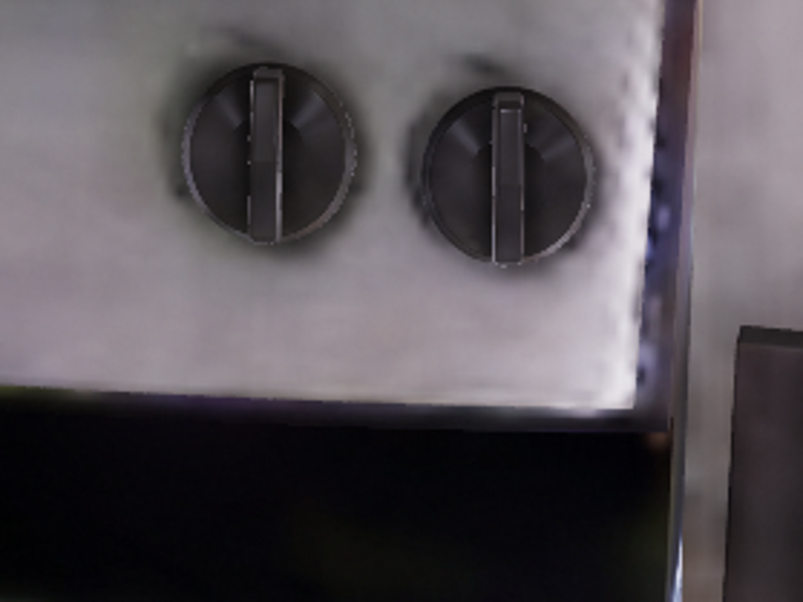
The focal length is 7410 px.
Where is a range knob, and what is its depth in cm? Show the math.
Pixel: (516, 182)
Opposite edges: (506, 87), (506, 264)
Size in the image = 264 − 87 = 177 px
True size ≈ 5.4 cm
Depth = focal length × true size / size in the image = 7410 × 5.4 / 177 = 226.1 cm
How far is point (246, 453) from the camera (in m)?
2.262
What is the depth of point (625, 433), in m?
2.240
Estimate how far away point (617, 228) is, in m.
2.199
